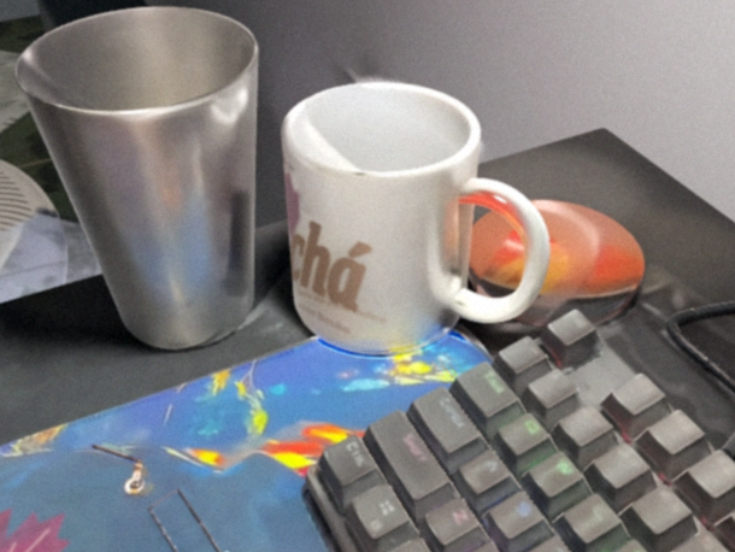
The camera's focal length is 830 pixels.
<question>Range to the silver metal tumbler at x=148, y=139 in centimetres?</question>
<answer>29.7cm</answer>
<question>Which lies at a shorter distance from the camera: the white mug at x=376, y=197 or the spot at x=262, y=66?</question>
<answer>The white mug at x=376, y=197</answer>
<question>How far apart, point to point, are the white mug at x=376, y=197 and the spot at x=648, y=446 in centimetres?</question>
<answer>13.4cm</answer>
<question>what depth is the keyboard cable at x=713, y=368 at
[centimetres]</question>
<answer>36.7cm</answer>
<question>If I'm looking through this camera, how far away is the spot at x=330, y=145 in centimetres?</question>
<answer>38.9cm</answer>
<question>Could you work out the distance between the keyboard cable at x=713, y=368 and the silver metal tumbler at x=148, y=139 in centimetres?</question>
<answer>25.8cm</answer>
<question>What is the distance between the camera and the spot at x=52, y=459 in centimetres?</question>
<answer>33.4cm</answer>
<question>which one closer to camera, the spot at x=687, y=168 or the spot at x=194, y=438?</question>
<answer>The spot at x=194, y=438</answer>
